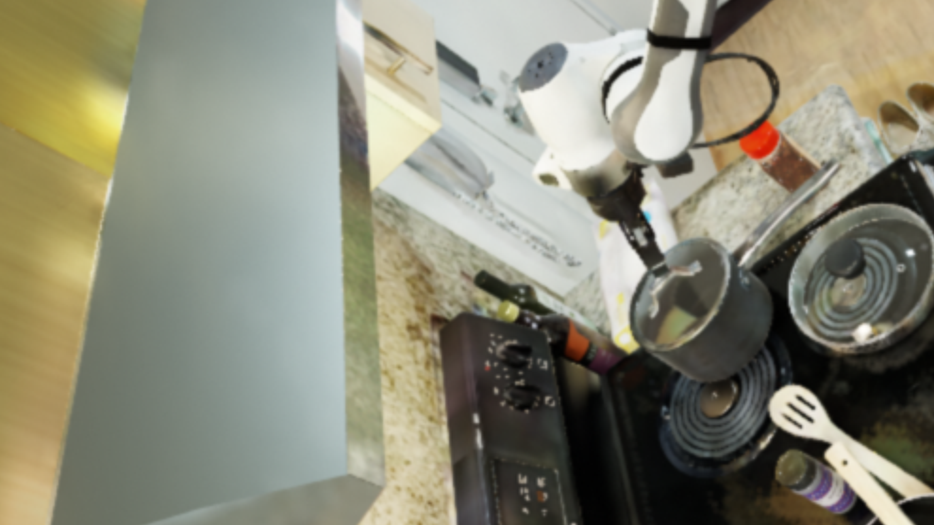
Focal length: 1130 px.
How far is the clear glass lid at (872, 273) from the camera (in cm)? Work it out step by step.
Physical span ~ 20.3 cm
Edge pixels: (809, 336), (924, 222)
Apparent span = sqrt((924 - 809)**2 + (336 - 222)**2) = 162 px
Distance from the camera = focal length * physical span / apparent span = 1130 * 20.3 / 162 = 141.6 cm
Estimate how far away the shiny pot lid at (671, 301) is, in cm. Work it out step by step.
Physical span ~ 17.5 cm
Edge pixels: (635, 338), (724, 249)
Apparent span = sqrt((724 - 635)**2 + (338 - 249)**2) = 126 px
Distance from the camera = focal length * physical span / apparent span = 1130 * 17.5 / 126 = 156.9 cm
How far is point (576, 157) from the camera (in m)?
1.325
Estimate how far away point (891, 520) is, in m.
1.196
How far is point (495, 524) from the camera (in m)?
1.393
